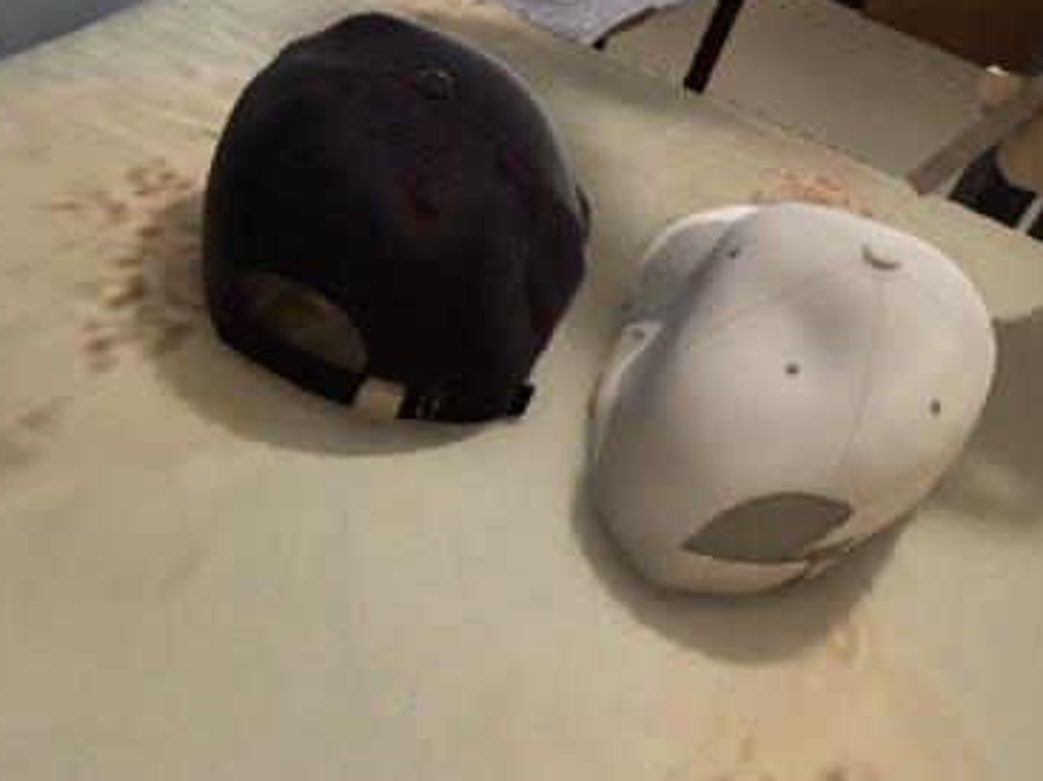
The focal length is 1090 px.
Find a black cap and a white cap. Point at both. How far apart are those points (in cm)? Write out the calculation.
Black cap: pixel (465, 218), depth ~ 41.3 cm
White cap: pixel (728, 417), depth ~ 40.2 cm
Gap in the image plane ~ 12.2 cm
Depth gap = 41.3 - 40.2 = 1.1 cm
Straight-line distance = sqrt(gap in the image plane**2 + depth gap**2) = sqrt(12.2**2 + 1.1**2) = 12.2 cm
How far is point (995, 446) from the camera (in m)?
0.571
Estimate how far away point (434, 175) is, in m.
0.416
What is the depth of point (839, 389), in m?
0.401
